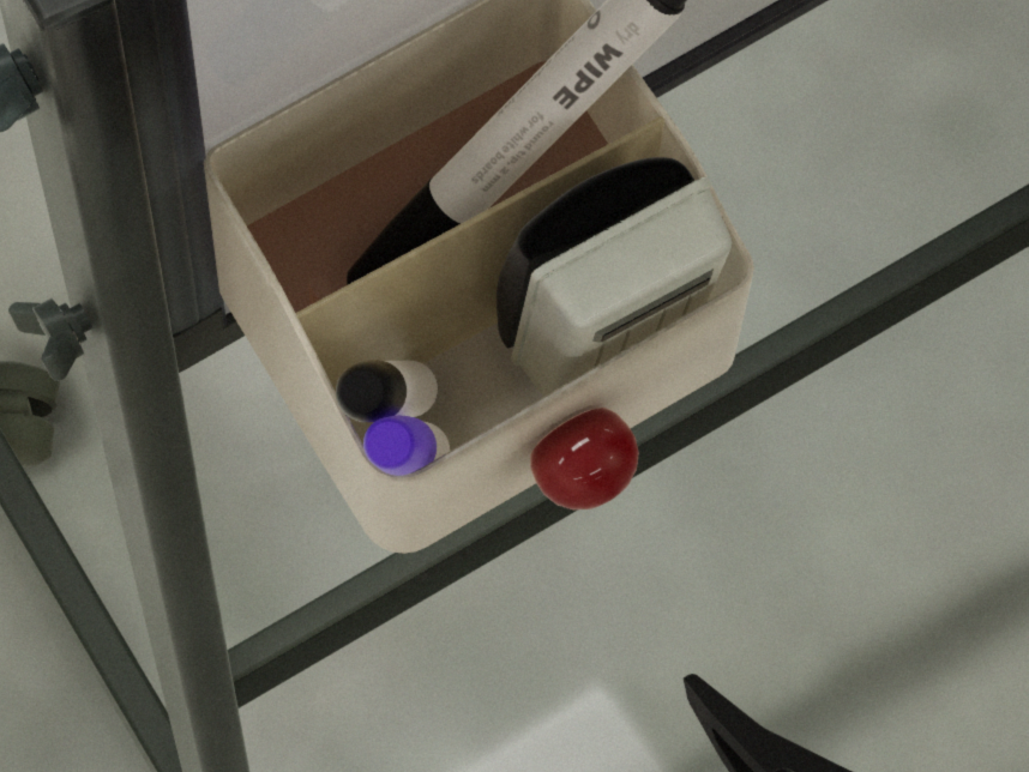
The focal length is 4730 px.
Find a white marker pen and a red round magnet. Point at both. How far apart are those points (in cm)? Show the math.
White marker pen: pixel (657, 10), depth ≈ 127.4 cm
Red round magnet: pixel (600, 468), depth ≈ 131.8 cm
Difference across the image ≈ 12.5 cm
Depth difference = 131.8 - 127.4 = 4.4 cm
Straight-line distance = √(difference across the image² + depth difference²) = √(12.5² + 4.4²) = 13.3 cm
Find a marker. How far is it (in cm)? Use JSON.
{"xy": [403, 381], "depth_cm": 129.8}
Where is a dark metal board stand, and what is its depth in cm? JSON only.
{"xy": [74, 5], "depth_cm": 112.8}
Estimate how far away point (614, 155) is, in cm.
130.6
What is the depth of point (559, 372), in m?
1.331
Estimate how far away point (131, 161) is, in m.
1.233
